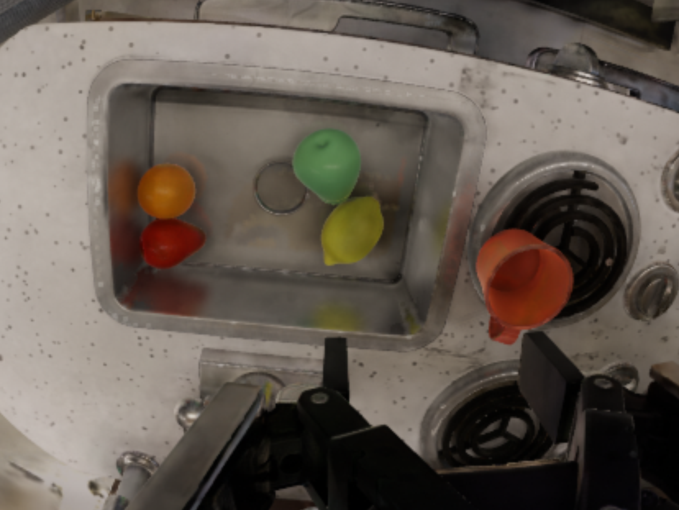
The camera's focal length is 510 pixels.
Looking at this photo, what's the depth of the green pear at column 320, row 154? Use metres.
roughly 0.334 m
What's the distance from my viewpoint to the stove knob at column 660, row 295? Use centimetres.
roughly 34.2 cm
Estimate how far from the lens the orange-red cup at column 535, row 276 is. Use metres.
roughly 0.323 m
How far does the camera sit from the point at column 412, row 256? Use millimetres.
roughly 394 mm
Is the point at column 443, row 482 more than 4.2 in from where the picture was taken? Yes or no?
no
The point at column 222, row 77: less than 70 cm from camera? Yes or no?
yes
